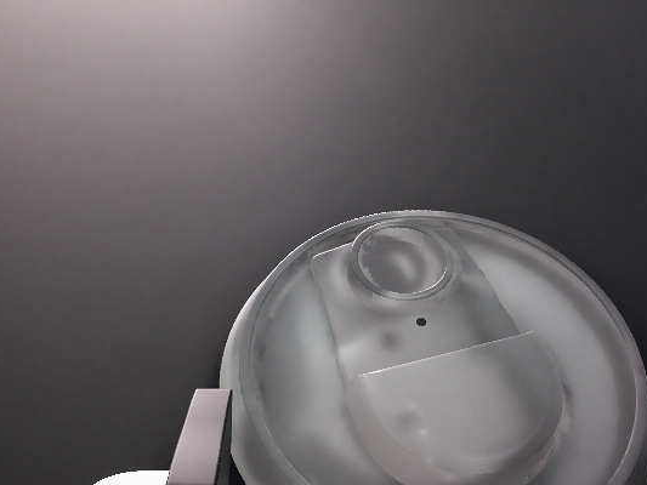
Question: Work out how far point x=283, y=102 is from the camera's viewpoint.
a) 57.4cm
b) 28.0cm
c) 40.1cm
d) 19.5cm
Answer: b) 28.0cm

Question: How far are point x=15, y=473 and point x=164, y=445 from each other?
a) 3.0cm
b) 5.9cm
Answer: a) 3.0cm

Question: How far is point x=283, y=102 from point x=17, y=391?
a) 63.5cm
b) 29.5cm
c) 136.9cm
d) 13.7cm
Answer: d) 13.7cm

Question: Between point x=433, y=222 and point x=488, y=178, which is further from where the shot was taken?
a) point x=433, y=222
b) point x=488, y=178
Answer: b) point x=488, y=178

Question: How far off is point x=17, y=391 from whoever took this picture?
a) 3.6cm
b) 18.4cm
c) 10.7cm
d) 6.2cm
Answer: b) 18.4cm

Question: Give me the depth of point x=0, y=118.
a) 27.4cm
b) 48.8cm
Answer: a) 27.4cm

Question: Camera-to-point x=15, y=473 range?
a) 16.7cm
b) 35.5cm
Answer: a) 16.7cm

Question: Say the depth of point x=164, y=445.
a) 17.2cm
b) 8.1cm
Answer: a) 17.2cm

